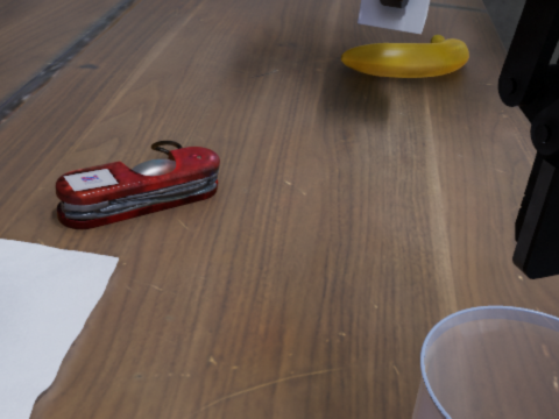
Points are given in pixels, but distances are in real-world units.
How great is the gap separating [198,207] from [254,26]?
431 millimetres

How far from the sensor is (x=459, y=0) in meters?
1.06

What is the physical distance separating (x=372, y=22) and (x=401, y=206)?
15.4cm

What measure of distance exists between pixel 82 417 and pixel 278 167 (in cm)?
27.3

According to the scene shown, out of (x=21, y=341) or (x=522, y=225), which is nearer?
(x=522, y=225)

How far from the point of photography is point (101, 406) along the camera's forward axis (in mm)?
323

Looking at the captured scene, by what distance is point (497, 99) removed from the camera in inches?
28.00

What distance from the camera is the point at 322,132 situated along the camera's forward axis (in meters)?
0.60

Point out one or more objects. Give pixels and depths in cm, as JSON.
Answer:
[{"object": "cube", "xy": [386, 19], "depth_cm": 54.8}, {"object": "red pocket knife", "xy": [161, 179], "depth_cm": 45.6}, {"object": "yellow banana", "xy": [441, 59], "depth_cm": 72.6}]

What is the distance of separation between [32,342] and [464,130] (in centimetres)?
43.0

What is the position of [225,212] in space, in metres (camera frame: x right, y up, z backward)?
(-0.037, -0.002, -0.477)

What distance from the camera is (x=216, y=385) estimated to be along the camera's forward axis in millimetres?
340

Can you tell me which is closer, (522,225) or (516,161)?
(522,225)

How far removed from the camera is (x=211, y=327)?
376 millimetres

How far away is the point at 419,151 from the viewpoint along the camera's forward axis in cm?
58.8

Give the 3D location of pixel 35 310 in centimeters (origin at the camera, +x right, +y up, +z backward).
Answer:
(-13.0, -5.4, -37.4)

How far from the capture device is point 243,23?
0.85m

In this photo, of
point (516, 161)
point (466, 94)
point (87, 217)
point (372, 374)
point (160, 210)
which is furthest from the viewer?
point (466, 94)
